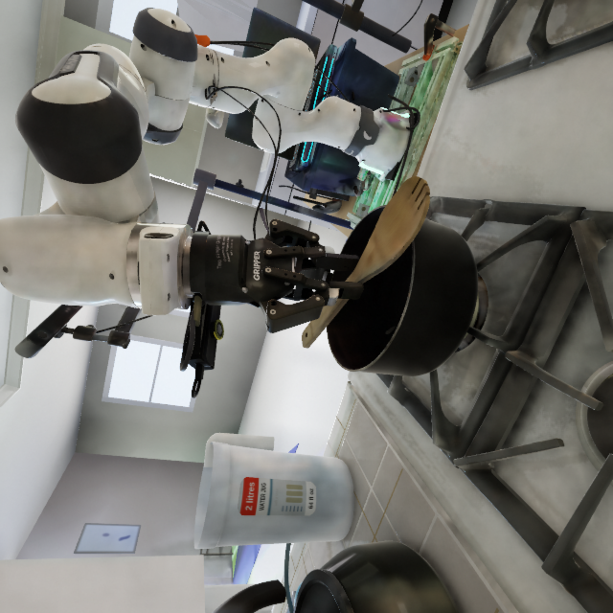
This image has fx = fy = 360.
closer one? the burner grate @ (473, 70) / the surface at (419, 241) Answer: the surface at (419, 241)
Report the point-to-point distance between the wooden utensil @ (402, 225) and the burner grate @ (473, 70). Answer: 11 in
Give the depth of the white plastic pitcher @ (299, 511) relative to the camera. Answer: 19 in
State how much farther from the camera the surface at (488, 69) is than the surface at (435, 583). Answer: 5 in
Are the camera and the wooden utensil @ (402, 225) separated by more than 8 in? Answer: yep
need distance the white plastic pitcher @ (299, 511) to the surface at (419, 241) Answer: 15 in
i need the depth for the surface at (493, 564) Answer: 12 in
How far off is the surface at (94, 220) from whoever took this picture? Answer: 13 in
